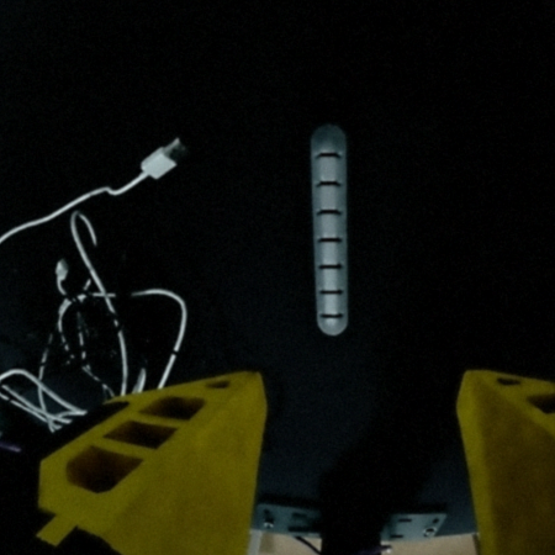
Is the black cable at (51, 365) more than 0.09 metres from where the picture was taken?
Yes.

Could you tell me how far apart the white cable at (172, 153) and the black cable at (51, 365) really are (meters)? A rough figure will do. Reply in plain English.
approx 0.19 metres

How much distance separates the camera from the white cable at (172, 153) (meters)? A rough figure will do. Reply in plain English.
Around 0.18 metres.

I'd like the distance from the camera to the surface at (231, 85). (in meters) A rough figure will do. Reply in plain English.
0.17 metres, roughly.

